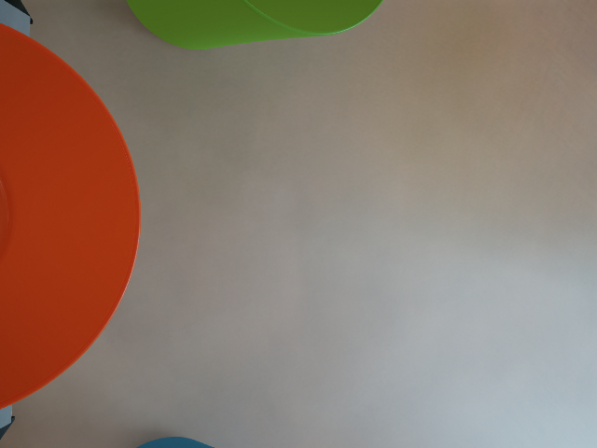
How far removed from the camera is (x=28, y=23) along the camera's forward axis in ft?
0.49

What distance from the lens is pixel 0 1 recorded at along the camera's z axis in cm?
13.7

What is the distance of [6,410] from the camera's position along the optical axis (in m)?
0.15

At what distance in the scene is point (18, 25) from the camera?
0.14 m

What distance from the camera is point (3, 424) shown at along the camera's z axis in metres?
0.14

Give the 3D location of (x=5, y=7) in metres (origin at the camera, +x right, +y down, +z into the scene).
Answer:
(-0.061, -0.045, 0.139)

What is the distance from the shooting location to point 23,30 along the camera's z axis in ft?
0.48

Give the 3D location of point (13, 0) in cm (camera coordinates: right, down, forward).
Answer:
(-6.1, -4.8, 14.3)

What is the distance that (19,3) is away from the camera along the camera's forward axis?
0.14 m

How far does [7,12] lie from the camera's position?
0.14m

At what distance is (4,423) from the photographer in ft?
0.48
